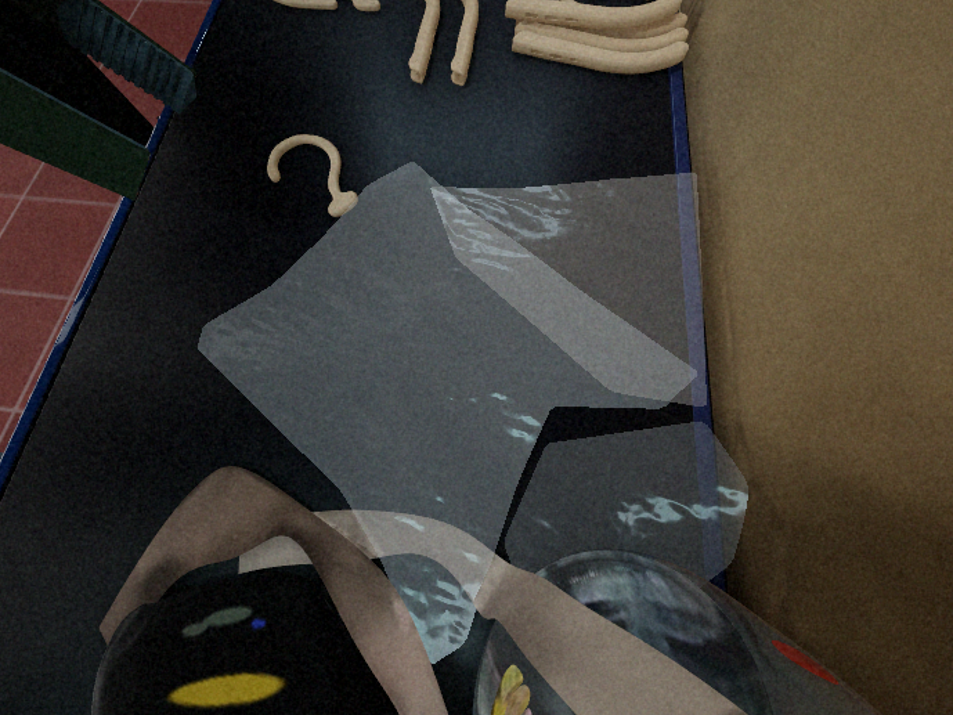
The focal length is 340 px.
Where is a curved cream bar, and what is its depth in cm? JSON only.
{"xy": [627, 33], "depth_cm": 25.7}
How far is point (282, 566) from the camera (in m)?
0.169
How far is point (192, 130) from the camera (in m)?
0.255
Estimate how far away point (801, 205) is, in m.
0.156
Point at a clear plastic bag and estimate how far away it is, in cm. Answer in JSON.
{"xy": [535, 291], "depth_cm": 18.3}
